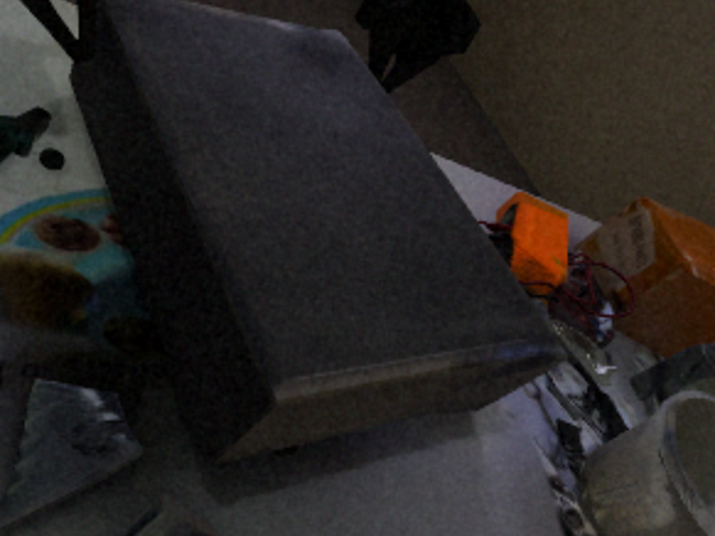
Query: How far into the scene is the spot at (409, 40), counting from the camera (centimeters)? No need to be exact.
Result: 61 cm
Query: How far into the scene is the large dark grey box at (224, 220), counting from the camera (centimeters)? No need to be exact.
Result: 34 cm
Query: How far into the scene is the spot at (359, 77), counting from the camera (centimeters)? No need to be exact.
Result: 56 cm
Query: How far into the scene is the spot at (475, 20), counting from the camera (centimeters)? No need to be exact.
Result: 61 cm
